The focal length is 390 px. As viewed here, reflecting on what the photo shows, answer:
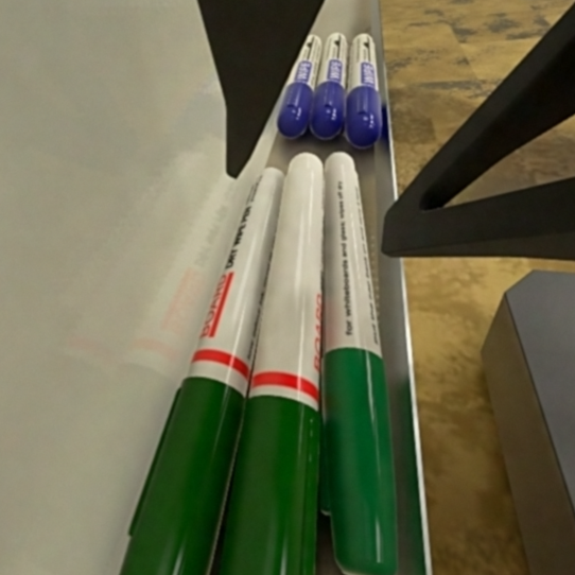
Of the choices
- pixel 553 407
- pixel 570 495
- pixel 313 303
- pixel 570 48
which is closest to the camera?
pixel 570 48

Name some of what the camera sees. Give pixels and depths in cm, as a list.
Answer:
- marker (344,330): 11.7 cm

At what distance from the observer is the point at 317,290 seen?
4.92 inches

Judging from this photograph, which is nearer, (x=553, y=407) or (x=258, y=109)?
(x=258, y=109)

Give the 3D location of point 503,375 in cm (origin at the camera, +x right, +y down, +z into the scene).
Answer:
(37.5, 12.9, 83.2)

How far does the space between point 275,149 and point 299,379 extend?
0.140m

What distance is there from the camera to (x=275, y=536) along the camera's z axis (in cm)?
8.9

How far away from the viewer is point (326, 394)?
111 millimetres

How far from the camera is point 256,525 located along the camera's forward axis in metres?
0.090

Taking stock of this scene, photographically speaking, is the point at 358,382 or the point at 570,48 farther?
the point at 358,382

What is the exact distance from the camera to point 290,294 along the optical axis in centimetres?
11.9

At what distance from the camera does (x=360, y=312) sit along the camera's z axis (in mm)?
121

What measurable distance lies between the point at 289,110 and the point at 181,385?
5.90 inches

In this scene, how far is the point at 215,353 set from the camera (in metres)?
0.113

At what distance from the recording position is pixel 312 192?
0.145 meters

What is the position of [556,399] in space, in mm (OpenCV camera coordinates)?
(378, 137, 691)

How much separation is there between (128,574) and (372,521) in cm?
4.9

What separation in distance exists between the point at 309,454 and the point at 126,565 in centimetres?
4.2
